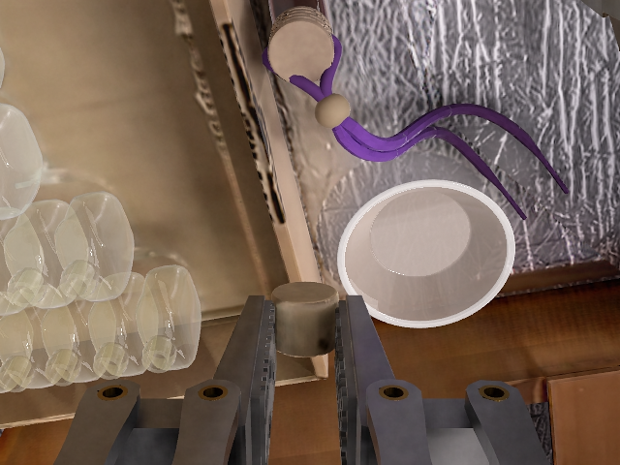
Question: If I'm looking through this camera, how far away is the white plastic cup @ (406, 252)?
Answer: approximately 30.4 centimetres

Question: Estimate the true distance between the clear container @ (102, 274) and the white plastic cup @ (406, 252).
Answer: approximately 12.4 centimetres

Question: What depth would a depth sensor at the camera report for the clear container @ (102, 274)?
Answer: approximately 26.3 centimetres

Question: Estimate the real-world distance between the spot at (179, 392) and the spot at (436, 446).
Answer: approximately 16.4 centimetres

